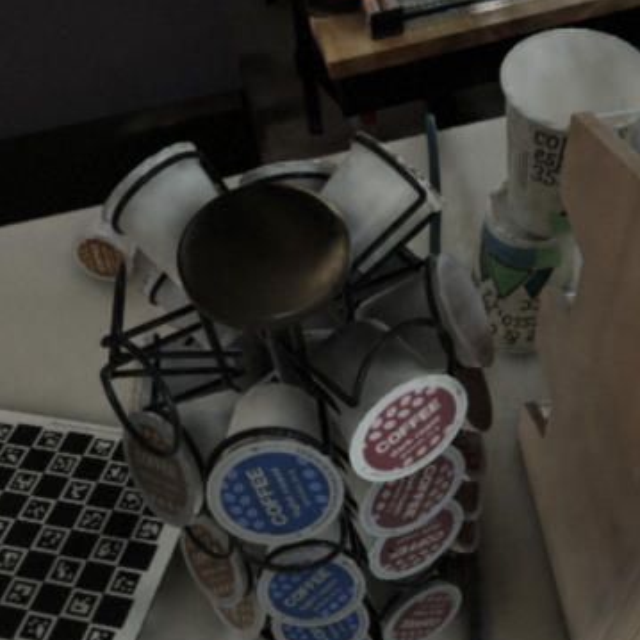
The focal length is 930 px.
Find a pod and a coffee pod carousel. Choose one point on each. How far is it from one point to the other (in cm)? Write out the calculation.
Pod: at (455, 314), depth ~ 36.3 cm
Coffee pod carousel: at (275, 270), depth ~ 33.7 cm
Difference across the image ~ 7.1 cm
Depth difference = 36.3 - 33.7 = 2.6 cm
Distance = sqrt(difference across the image**2 + depth difference**2) = sqrt(7.1**2 + 2.6**2) = 7.6 cm
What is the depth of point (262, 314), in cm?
32.8
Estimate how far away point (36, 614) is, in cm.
55.5
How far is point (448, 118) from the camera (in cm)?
188.1
